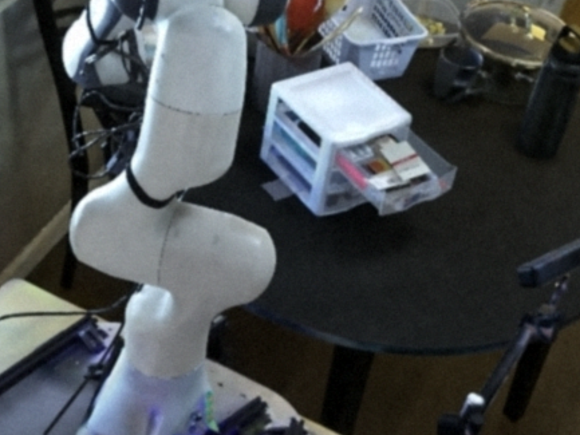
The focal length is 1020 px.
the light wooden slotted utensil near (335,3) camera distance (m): 2.00
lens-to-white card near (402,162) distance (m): 1.78
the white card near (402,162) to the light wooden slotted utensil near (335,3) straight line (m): 0.41
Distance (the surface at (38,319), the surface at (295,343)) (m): 1.09
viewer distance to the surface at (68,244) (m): 2.55
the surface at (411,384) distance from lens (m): 2.58
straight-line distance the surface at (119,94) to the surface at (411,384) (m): 1.27
